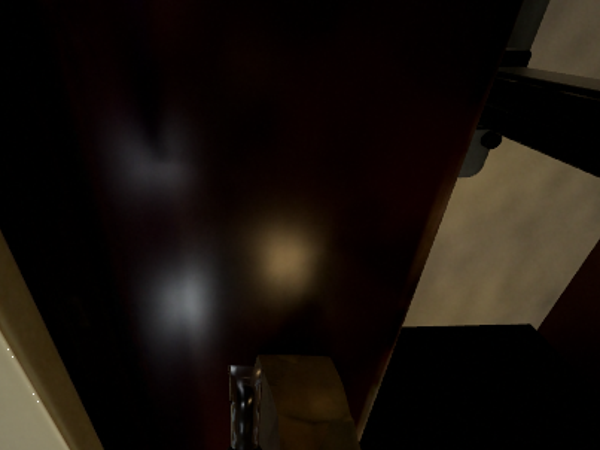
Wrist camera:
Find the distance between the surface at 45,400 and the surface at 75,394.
4 cm.
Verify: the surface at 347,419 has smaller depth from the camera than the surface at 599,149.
Yes.
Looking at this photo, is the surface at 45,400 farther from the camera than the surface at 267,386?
No.
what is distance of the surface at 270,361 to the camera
47 cm.
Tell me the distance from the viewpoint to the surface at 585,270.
163 cm.
